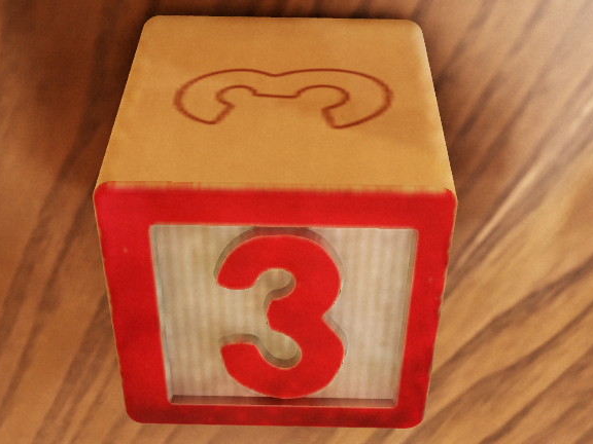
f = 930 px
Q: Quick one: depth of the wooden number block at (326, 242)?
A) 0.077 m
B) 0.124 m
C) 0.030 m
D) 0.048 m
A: A
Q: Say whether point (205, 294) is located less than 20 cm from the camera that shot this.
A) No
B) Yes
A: B
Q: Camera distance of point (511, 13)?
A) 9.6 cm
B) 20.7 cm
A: A
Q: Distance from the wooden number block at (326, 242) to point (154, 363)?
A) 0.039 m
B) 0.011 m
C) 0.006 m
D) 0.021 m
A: D
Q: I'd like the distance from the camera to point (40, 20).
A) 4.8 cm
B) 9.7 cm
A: B
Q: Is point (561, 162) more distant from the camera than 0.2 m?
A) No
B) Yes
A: A
